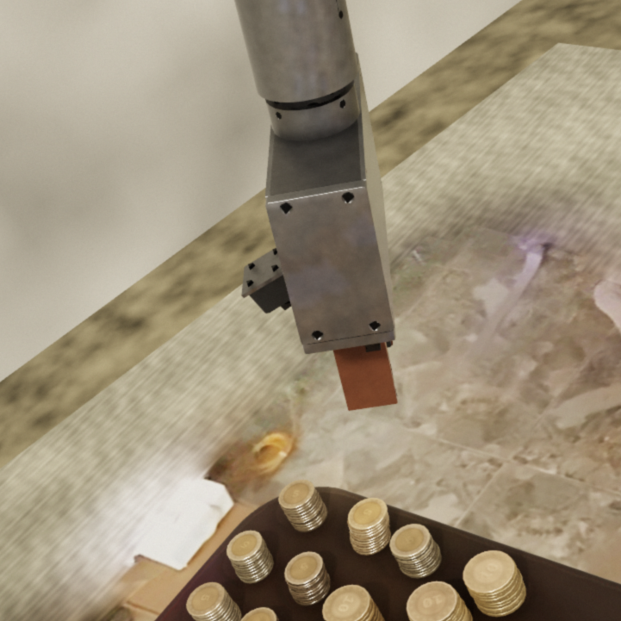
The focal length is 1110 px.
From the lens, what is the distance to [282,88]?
0.496 meters

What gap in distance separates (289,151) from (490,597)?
248 mm

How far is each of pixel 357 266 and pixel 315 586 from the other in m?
0.223

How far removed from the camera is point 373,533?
0.637 m

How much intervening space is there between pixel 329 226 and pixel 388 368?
0.122m

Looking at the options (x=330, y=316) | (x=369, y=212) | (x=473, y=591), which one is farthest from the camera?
(x=473, y=591)

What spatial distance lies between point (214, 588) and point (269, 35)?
0.322 metres

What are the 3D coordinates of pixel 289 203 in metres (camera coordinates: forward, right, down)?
(0.472, -0.009, -0.045)

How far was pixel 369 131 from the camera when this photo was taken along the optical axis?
580 millimetres

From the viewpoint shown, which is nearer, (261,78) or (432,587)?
(261,78)

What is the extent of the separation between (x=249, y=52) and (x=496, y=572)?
28.7 centimetres

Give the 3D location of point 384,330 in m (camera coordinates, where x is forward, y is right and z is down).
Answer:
(0.510, 0.034, 0.009)

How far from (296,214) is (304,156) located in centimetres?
3.7

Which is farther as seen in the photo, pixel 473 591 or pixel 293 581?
pixel 293 581

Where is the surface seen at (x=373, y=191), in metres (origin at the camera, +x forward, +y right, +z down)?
(0.518, 0.029, -0.055)

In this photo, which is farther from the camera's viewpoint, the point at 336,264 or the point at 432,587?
the point at 432,587

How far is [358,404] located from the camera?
0.593 m

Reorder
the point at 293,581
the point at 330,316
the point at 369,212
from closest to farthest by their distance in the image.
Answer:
the point at 369,212
the point at 330,316
the point at 293,581

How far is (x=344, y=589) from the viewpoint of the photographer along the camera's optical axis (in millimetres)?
595

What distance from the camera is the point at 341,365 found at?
1.885ft

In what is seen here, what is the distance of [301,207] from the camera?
47.3 cm

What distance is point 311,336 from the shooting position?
1.681 ft

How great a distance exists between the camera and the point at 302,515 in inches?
26.45
